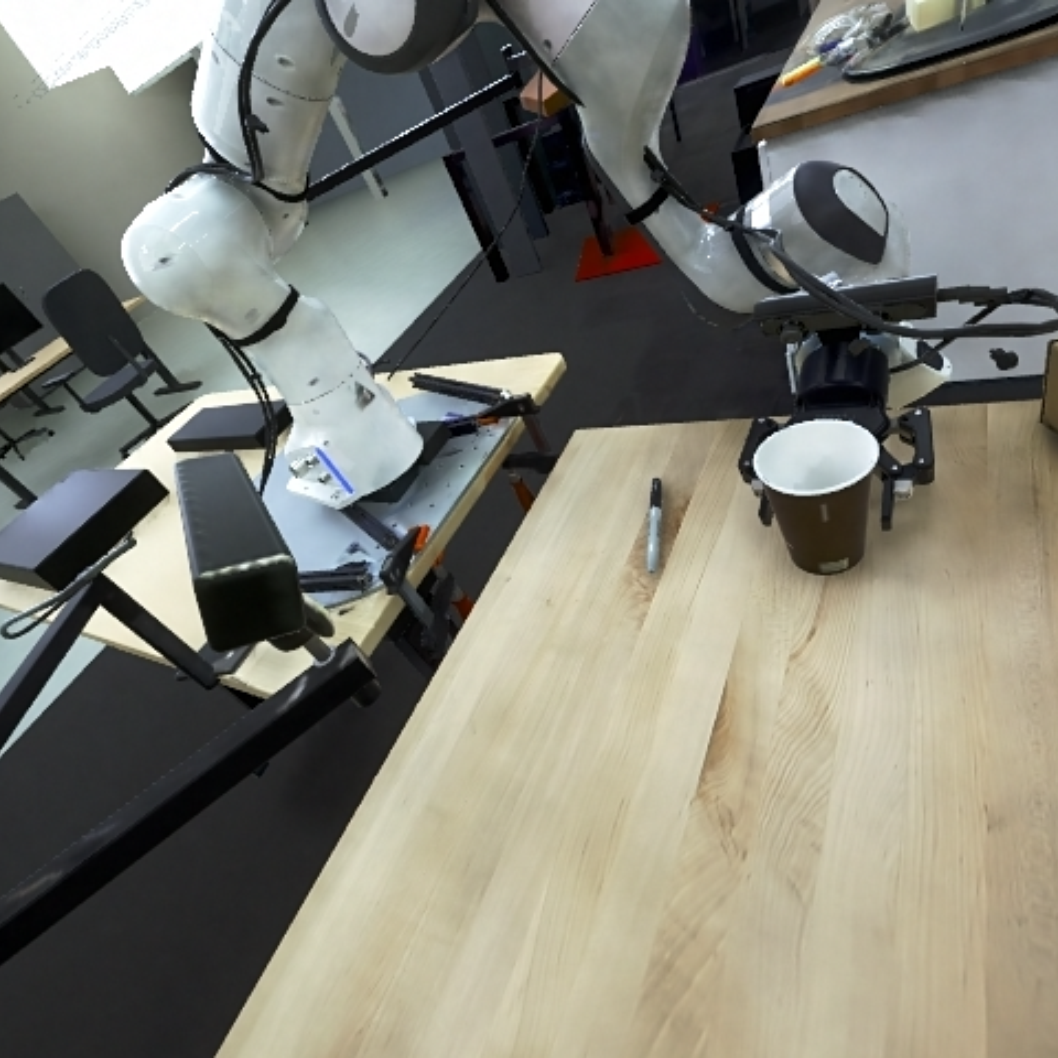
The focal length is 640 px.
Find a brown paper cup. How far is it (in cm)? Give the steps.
Pixel: (832, 519)
Opposite edges: (800, 568), (821, 418)
Apparent size = √((821 - 800)² + (568 - 418)²) = 151 px
True size ≈ 12.6 cm
Depth = focal length · true size / apparent size = 640 · 12.6 / 151 = 53.4 cm
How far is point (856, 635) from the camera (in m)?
0.49
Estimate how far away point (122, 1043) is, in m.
1.44
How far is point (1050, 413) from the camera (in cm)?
54.8
